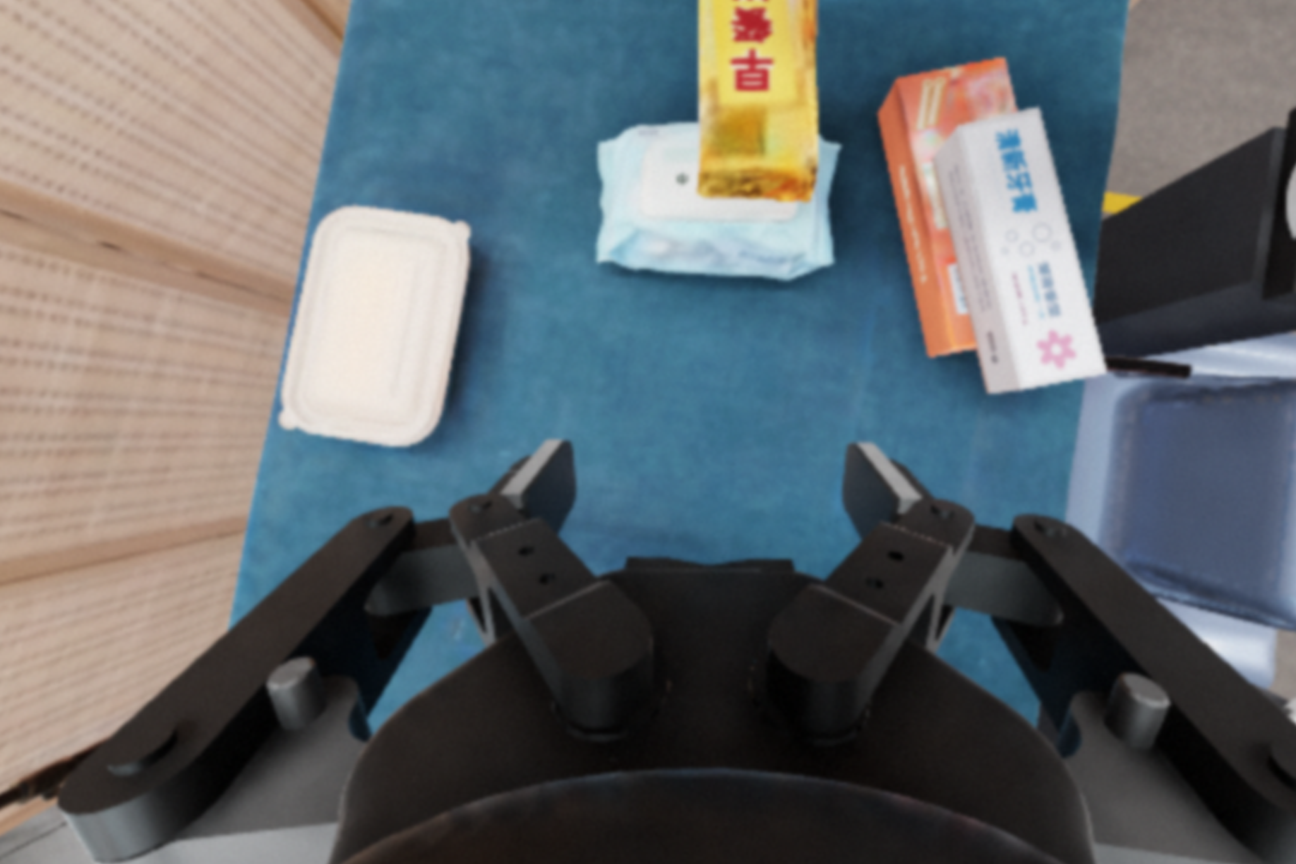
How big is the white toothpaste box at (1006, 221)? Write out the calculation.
True size ≈ 19.2 cm
Opposite edges: (981, 120), (1047, 383)
Size in the image = sqrt((1047 - 981)^2 + (383 - 120)^2) = 271 px
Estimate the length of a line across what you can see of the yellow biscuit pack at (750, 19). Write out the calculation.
True size ≈ 5.7 cm
Opposite edges: (698, 19), (815, 20)
Size in the image = sqrt((815 - 698)^2 + (20 - 19)^2) = 117 px
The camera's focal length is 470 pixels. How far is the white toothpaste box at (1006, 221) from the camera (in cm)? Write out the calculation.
Depth = focal length * true size / size in the image = 470 * 19.2 / 271 = 33.3 cm
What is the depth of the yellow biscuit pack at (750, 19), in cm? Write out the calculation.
Depth = focal length * true size / size in the image = 470 * 5.7 / 117 = 22.9 cm
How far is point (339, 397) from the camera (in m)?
0.379
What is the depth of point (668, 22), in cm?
42.9
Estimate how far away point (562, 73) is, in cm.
43.0
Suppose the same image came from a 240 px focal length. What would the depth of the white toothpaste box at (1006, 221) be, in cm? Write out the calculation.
Depth = focal length * true size / size in the image = 240 * 19.2 / 271 = 17.0 cm
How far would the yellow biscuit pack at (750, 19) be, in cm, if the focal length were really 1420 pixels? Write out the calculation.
Depth = focal length * true size / size in the image = 1420 * 5.7 / 117 = 69.2 cm
